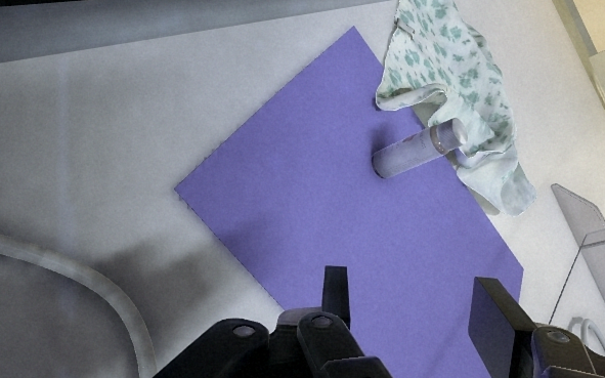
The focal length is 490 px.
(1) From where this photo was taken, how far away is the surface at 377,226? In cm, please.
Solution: about 37.4 centimeters
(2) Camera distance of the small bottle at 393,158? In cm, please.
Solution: about 37.6 centimeters
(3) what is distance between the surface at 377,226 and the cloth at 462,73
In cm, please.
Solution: about 28.2 centimeters
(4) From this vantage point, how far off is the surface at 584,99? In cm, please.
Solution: about 96.5 centimeters
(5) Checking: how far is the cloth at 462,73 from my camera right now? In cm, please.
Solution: about 56.1 centimeters
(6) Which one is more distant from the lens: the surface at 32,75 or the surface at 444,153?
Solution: the surface at 444,153
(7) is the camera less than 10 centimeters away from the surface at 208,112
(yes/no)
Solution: no
